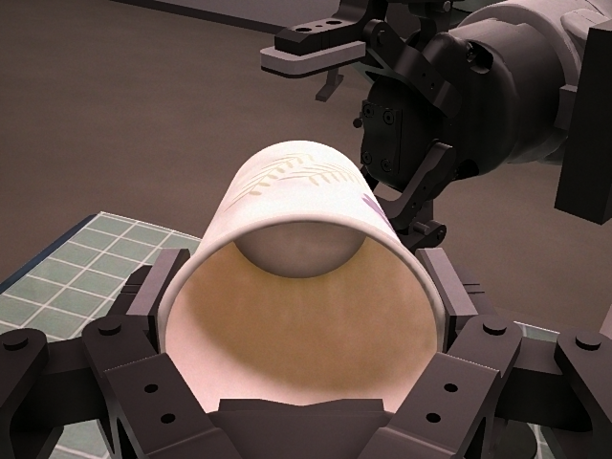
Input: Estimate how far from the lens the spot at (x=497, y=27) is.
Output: 32.5 cm
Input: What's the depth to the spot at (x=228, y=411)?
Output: 12.1 cm
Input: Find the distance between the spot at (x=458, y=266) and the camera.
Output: 18.0 cm
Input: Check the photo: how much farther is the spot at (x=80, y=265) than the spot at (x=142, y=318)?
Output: 55.6 cm
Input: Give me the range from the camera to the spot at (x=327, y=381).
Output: 19.4 cm
